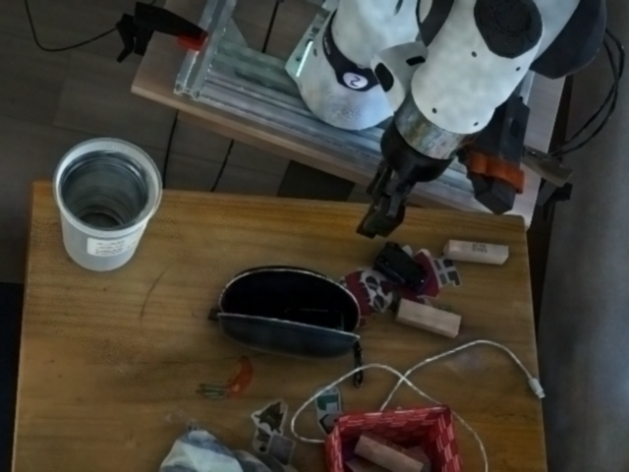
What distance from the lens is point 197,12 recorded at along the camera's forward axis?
2.050m

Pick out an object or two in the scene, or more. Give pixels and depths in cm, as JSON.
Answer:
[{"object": "clear container", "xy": [86, 241], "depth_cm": 151.8}, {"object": "wooden block", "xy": [405, 458], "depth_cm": 152.4}, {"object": "black open case", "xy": [250, 320], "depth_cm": 154.4}, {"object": "toy car", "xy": [419, 275], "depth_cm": 167.3}, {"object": "white cable", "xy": [533, 382], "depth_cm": 164.8}]

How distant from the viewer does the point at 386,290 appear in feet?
5.476

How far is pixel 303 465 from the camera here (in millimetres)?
1558

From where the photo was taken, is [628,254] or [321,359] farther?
[628,254]

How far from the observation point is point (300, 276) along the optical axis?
1.618 m

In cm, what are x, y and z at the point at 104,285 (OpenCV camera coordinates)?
(-24.0, 5.7, 159.8)

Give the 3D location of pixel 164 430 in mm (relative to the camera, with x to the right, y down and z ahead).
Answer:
(-166, 215, 1542)

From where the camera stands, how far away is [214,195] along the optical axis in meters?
1.675

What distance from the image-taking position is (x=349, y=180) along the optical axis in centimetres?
205.9

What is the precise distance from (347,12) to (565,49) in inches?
18.85

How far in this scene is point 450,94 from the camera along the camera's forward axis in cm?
131.4

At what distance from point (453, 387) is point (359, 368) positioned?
15.3 centimetres

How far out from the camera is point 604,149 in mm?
2551

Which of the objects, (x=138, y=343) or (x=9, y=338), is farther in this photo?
(x=9, y=338)

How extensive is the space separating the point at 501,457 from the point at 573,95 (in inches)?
52.12

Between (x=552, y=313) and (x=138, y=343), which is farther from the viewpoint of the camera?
(x=552, y=313)

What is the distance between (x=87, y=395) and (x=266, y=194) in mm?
1241
